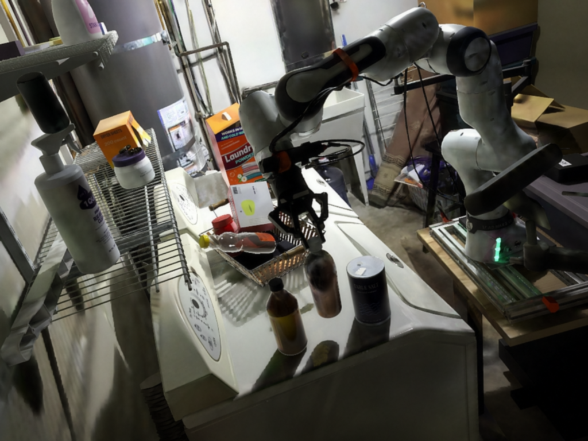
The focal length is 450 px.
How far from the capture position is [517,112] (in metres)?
2.333

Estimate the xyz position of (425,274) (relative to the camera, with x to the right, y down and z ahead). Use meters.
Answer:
(0.760, 0.311, 2.635)

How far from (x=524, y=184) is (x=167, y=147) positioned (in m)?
1.846

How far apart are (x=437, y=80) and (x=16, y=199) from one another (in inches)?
55.08

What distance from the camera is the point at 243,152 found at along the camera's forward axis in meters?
1.768

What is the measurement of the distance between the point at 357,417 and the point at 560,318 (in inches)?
23.38

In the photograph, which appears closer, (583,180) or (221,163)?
(583,180)

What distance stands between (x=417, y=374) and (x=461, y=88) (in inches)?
27.75

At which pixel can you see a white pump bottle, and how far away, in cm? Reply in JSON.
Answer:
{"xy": [66, 180], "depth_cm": 78.8}

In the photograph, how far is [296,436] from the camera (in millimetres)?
1023

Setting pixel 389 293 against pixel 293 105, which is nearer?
pixel 293 105

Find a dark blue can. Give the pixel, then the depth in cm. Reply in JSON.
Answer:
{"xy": [370, 304], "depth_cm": 100.9}

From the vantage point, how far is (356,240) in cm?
141.5

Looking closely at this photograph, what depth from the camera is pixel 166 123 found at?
2143 millimetres

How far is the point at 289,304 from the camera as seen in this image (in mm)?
955

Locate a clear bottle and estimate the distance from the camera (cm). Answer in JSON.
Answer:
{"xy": [243, 243], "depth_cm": 130.6}

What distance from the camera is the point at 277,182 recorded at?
3.087ft

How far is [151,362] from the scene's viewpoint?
77.31 inches

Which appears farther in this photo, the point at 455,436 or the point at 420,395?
the point at 455,436

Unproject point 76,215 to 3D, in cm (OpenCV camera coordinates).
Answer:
(-39.0, -0.9, 81.4)
